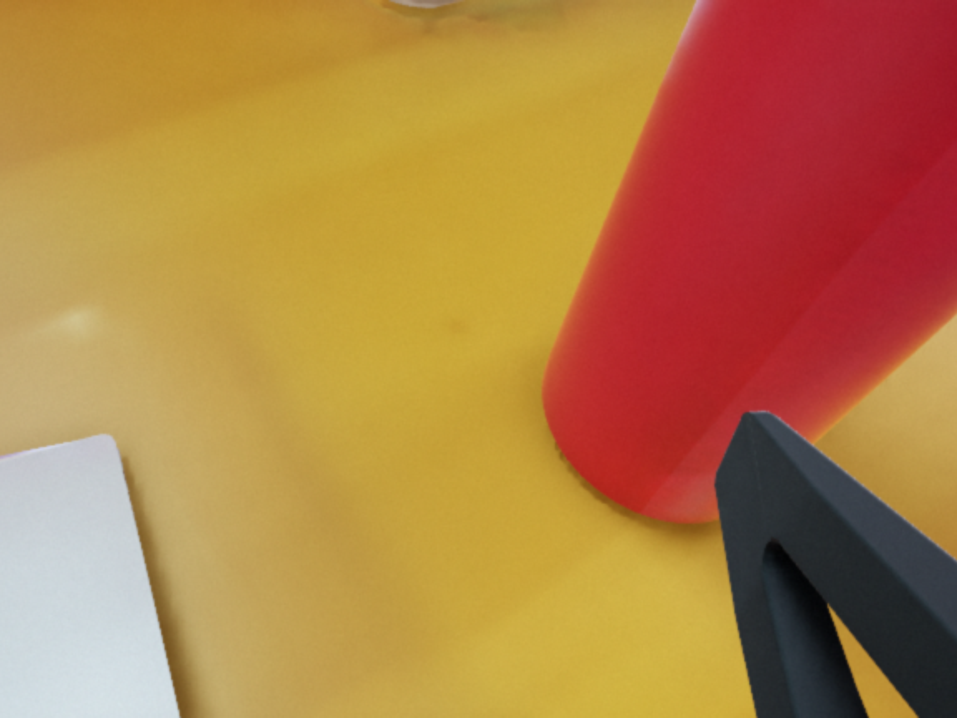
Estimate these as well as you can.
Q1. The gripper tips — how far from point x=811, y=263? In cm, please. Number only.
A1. 10.4

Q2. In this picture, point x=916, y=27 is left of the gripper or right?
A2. right

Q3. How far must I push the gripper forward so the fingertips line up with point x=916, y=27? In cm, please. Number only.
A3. 5.2

